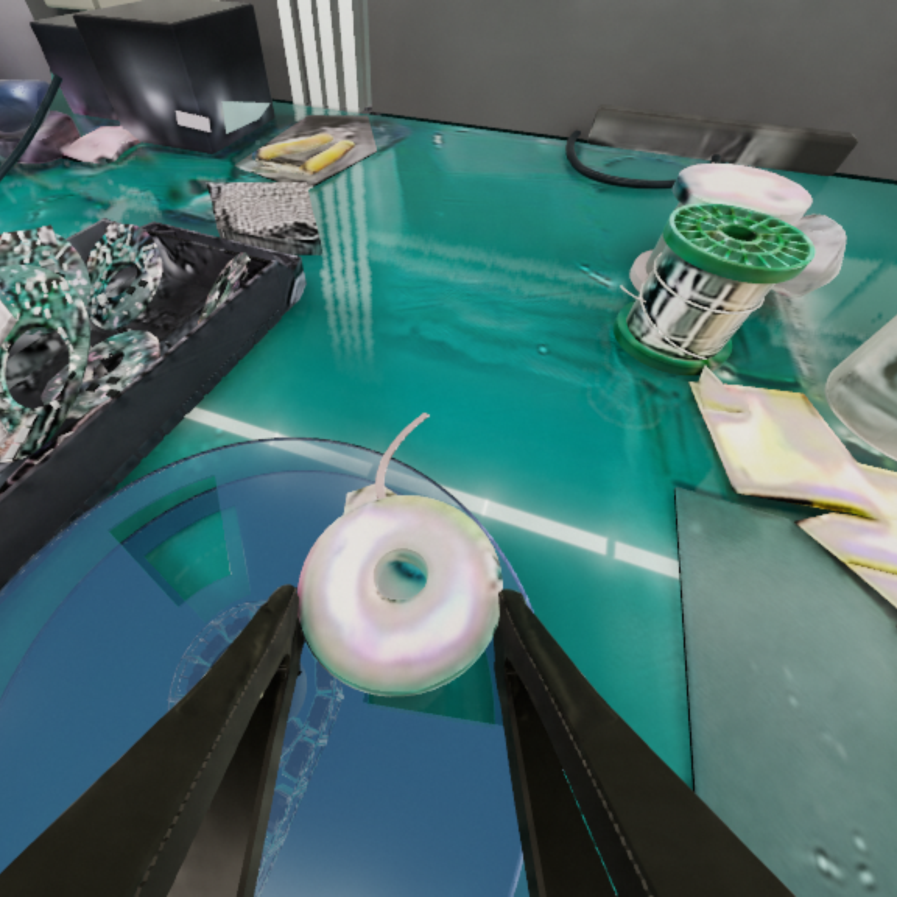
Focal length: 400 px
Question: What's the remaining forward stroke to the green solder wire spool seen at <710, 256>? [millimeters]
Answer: 143 millimeters

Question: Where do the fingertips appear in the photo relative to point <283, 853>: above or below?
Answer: above

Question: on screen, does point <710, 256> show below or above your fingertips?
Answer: above

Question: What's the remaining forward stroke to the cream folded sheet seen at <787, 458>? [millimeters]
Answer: 97 millimeters

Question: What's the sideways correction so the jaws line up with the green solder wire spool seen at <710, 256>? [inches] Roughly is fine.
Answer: right by 6 inches

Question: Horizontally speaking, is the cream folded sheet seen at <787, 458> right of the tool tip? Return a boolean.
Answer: true

